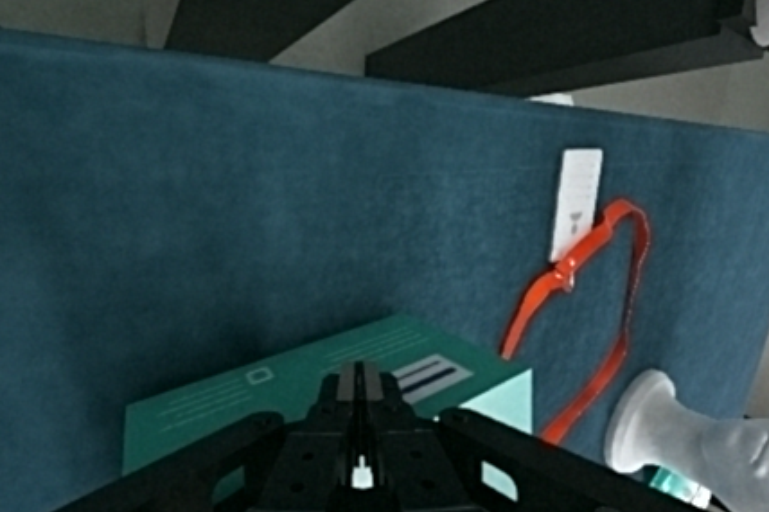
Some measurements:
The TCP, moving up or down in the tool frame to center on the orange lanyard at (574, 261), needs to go 1.3 in up.
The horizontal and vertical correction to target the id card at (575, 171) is 7.2 in to the right and 4.2 in up.
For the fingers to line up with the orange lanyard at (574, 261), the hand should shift 7.3 in to the right.
